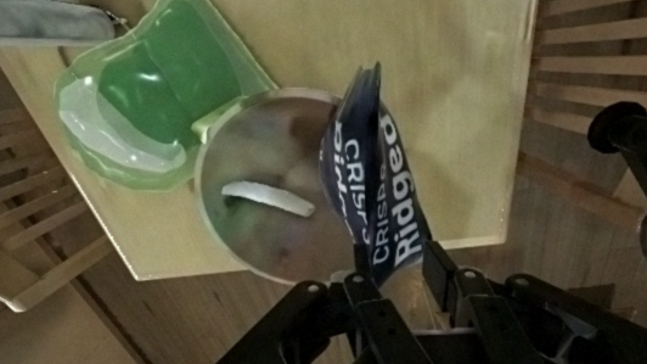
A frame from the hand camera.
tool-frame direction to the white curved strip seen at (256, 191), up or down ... Down.
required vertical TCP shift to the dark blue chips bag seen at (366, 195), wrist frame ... Up by 22mm.
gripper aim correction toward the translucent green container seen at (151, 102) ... Left by 231mm, then up by 89mm.
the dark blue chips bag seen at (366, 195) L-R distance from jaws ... Left by 11mm.
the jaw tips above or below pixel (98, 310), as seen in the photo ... Above.
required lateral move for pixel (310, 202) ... Left.
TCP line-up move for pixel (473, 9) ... Right by 144mm, then up by 204mm.
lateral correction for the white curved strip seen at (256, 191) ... Left by 159mm.
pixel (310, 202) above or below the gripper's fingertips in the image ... Above.
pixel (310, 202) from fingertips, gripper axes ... Left by 79mm, then down by 64mm, then forward by 350mm.
